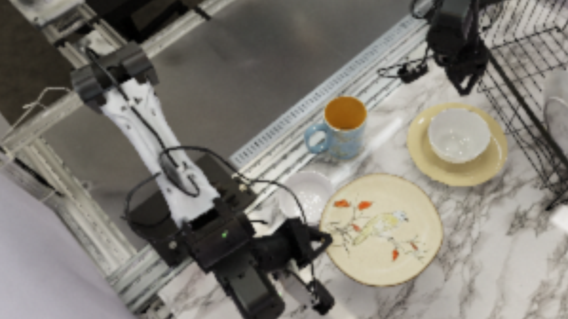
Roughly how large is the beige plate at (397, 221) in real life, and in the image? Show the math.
Physical span ≈ 19.3 cm
Opposite edges: (340, 189), (422, 271)
Apparent span = sqrt((422 - 340)^2 + (271 - 189)^2) = 116 px
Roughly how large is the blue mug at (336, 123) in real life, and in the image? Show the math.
Physical span ≈ 12.7 cm
Opposite edges: (332, 157), (340, 95)
Apparent span = sqrt((340 - 332)^2 + (157 - 95)^2) = 63 px
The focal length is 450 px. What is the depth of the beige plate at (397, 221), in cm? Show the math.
Distance = focal length * physical span / apparent span = 450 * 19.3 / 116 = 74.9 cm
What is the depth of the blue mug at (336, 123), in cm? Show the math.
Distance = focal length * physical span / apparent span = 450 * 12.7 / 63 = 90.7 cm
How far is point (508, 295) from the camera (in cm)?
80.8
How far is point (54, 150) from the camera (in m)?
1.01
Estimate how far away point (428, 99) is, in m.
1.00
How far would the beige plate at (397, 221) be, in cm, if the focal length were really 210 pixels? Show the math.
Distance = focal length * physical span / apparent span = 210 * 19.3 / 116 = 34.9 cm
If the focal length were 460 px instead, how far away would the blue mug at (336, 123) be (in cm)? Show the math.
Distance = focal length * physical span / apparent span = 460 * 12.7 / 63 = 92.7 cm
